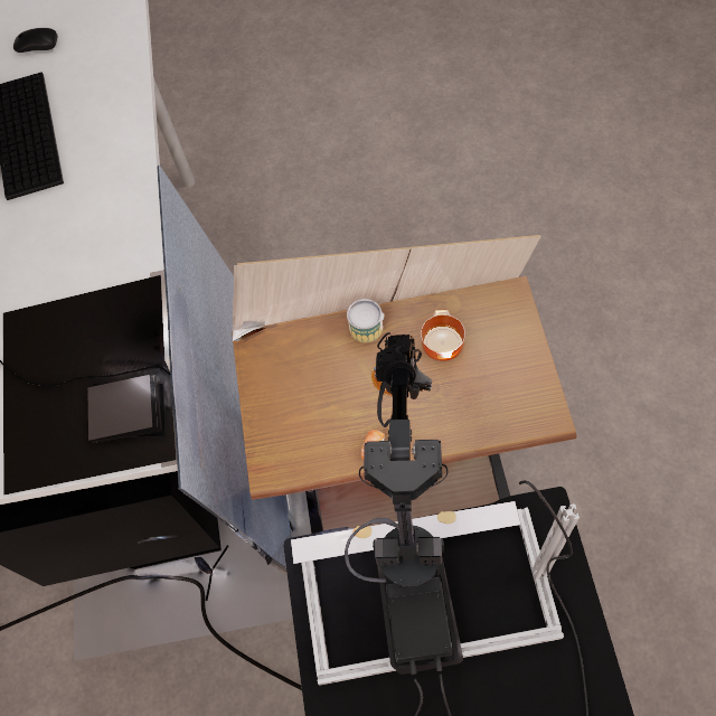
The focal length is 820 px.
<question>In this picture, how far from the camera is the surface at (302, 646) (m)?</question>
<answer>1.38 m.</answer>
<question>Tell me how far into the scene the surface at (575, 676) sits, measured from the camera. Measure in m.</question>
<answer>1.32 m.</answer>
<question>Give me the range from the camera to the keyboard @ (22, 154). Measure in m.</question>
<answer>1.85 m.</answer>
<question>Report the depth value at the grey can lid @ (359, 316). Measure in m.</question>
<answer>1.56 m.</answer>
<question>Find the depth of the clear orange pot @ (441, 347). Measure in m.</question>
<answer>1.57 m.</answer>
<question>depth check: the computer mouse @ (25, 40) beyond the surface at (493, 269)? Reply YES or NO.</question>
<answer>YES.</answer>
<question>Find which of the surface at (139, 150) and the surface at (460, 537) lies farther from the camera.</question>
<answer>The surface at (139, 150).</answer>
